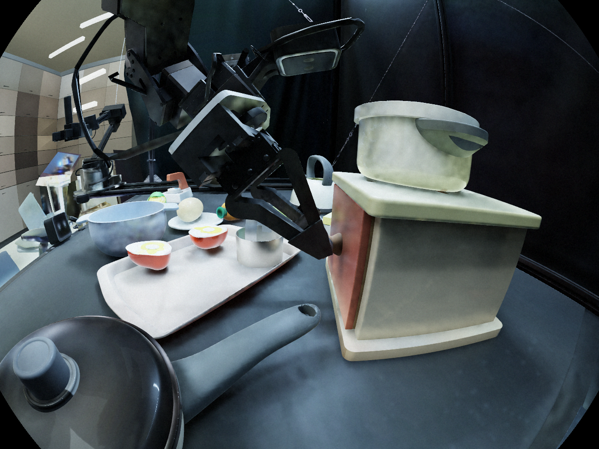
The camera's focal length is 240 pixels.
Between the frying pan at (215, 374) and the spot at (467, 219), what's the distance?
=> 6.0 in.
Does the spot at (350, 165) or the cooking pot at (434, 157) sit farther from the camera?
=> The spot at (350, 165).
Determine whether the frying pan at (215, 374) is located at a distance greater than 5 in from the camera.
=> No.
